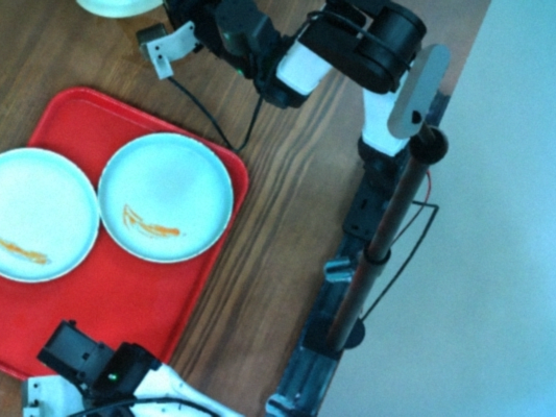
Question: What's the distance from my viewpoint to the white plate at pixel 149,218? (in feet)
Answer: About 7.9 ft from the camera.

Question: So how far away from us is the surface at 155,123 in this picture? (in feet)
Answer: About 8.0 ft from the camera.

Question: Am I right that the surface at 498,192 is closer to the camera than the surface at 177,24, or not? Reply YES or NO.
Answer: NO

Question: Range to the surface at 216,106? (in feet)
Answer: That's 8.1 ft.

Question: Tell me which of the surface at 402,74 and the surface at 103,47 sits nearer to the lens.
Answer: It looks like the surface at 402,74 is nearer.

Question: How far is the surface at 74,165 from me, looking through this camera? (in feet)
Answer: The depth is 7.9 ft.

